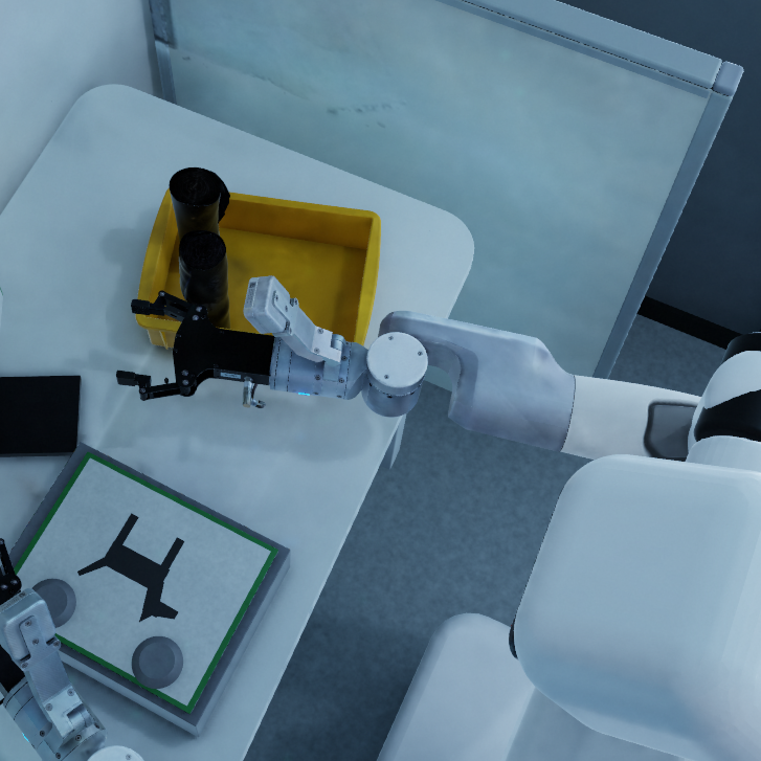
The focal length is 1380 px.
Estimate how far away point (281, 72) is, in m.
1.774
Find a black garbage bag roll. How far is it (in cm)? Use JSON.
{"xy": [209, 201], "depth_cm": 144.5}
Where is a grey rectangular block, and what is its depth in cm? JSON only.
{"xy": [124, 567], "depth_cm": 136.2}
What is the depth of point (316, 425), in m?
1.498
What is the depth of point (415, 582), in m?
2.162
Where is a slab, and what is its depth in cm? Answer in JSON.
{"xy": [264, 591], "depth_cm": 135.3}
